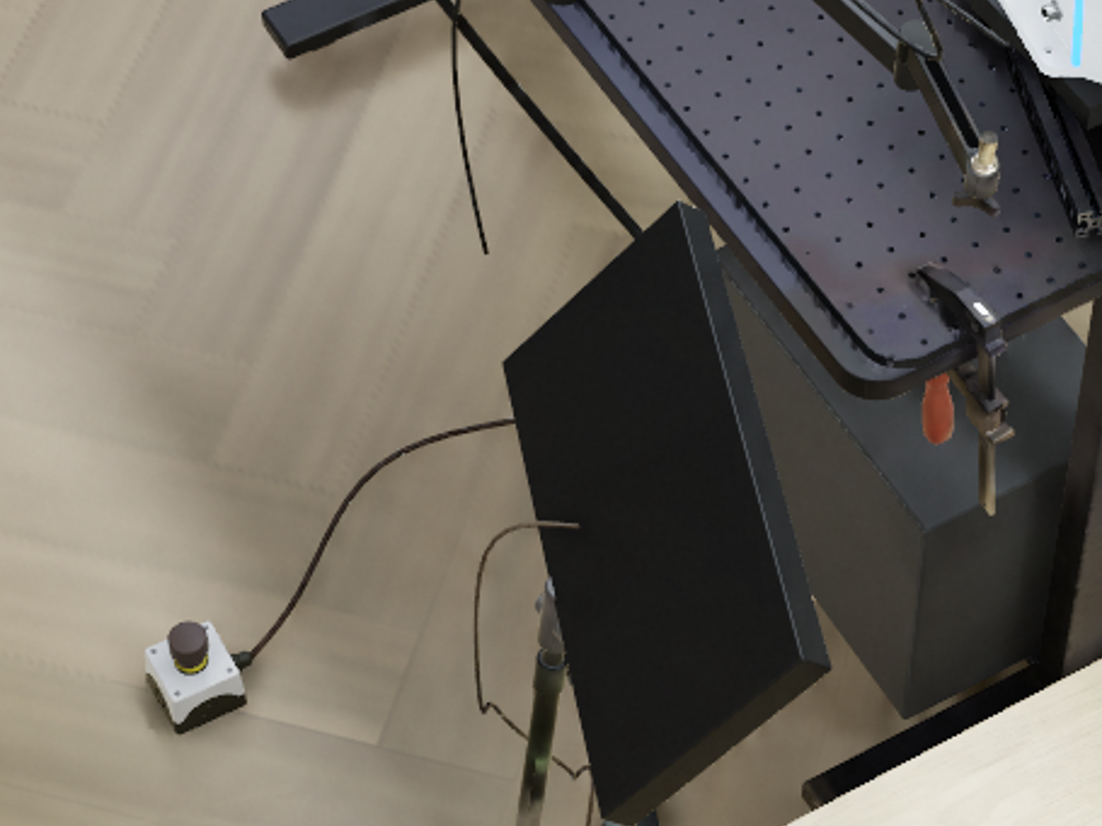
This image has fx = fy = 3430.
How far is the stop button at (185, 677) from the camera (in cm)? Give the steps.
Actual size ≈ 9.5 cm
Edges: (152, 694), (233, 654)
Apparent size = sqrt((233 - 152)^2 + (694 - 654)^2) = 90 px
Distance = focal length * actual size / apparent size = 3430 * 9.5 / 90 = 362.1 cm
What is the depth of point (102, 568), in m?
3.556
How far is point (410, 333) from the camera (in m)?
3.754
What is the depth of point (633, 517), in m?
2.330
